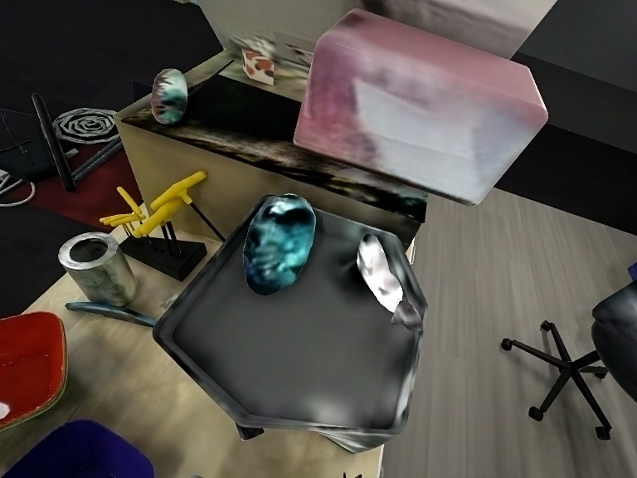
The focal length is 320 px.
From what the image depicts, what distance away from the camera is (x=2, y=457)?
1.994 ft

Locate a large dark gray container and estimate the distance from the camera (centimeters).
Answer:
(356, 368), 51.5 centimeters

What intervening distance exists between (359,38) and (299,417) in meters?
0.624

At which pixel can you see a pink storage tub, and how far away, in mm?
(405,86), 546 mm

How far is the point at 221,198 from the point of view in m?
0.809

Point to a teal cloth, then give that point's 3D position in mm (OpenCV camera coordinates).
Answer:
(284, 231), at (-54, -12, 550)

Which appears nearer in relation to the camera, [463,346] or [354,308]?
[354,308]

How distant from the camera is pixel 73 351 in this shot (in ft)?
2.386

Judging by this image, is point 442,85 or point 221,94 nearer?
point 442,85

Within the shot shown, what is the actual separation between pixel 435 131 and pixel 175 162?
571mm

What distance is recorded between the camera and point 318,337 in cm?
53.5

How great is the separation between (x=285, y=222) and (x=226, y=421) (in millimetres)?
425

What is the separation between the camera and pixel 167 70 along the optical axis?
2.669 feet

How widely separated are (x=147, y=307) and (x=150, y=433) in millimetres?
273

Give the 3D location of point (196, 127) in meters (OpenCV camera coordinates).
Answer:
(-0.257, -0.243, 0.737)

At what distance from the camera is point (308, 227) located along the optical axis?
22.34 inches

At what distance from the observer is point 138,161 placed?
80.5 cm

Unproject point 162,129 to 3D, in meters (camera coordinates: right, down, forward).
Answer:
(-0.318, -0.229, 0.714)

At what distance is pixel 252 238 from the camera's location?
0.552m

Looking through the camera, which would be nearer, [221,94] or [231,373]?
[231,373]

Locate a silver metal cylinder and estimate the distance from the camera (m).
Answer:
(99, 261), 0.691 m
